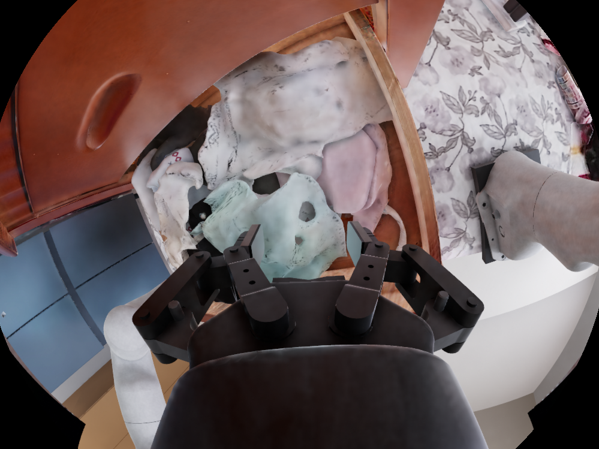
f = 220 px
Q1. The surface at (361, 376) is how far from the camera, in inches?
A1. The depth is 0.9 in.

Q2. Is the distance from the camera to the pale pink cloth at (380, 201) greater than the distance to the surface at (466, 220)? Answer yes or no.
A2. no

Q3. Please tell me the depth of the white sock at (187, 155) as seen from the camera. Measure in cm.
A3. The depth is 24.1 cm.

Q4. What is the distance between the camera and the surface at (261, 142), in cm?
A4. Maybe 21.6 cm.

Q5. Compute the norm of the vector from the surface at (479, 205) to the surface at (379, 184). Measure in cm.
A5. ~27.4 cm

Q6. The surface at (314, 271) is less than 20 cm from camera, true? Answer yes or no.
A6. no

